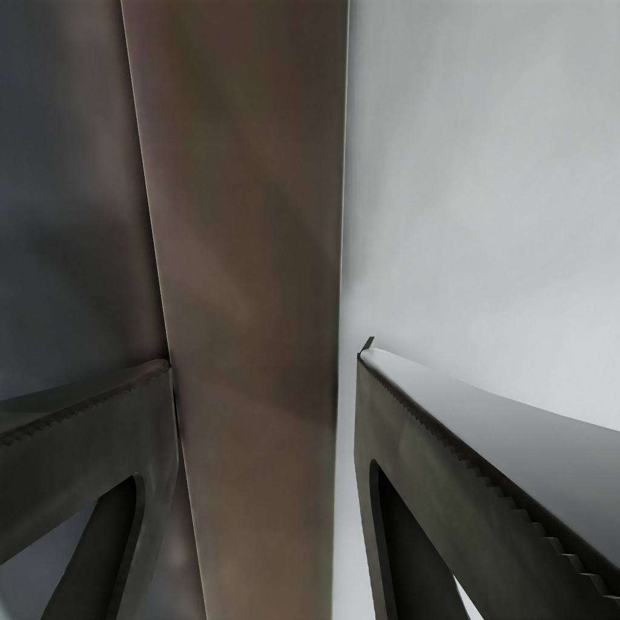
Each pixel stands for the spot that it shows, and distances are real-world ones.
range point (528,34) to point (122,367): 7.8 cm.
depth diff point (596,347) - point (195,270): 3.0 cm.
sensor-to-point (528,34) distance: 7.3 cm.
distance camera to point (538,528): 2.0 cm.
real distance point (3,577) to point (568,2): 13.8 cm.
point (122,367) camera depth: 7.8 cm.
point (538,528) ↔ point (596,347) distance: 8.8 cm.
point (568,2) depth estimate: 7.2 cm.
